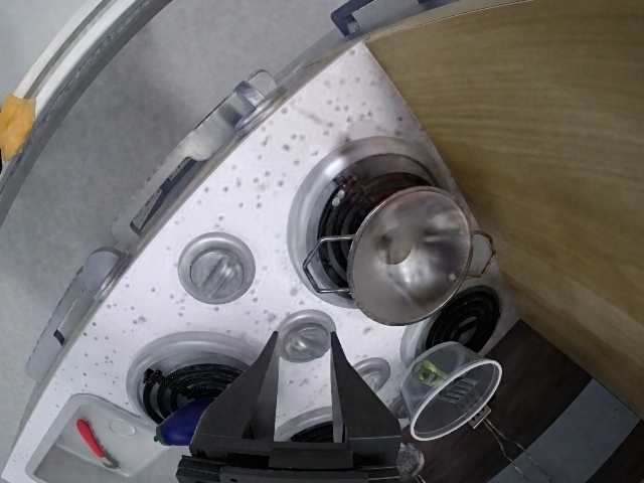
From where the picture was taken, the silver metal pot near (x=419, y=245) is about 24 cm away.
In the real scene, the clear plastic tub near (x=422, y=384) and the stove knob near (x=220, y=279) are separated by 20 cm, point to point.
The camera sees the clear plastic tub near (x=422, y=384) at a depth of 26 cm.
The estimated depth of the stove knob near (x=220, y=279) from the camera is 20 cm.
